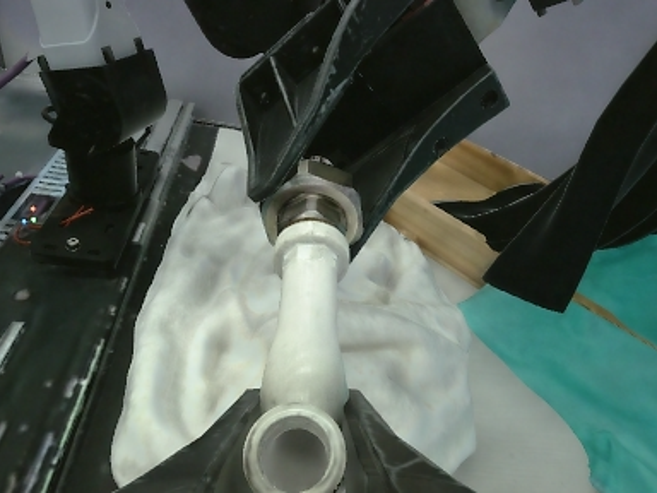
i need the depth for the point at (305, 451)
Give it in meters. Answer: 0.117
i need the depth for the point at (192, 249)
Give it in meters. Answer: 0.432
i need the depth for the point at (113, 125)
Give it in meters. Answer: 0.357
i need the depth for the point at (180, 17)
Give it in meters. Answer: 0.636
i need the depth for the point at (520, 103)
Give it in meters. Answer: 0.751
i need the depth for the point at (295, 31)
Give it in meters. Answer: 0.201
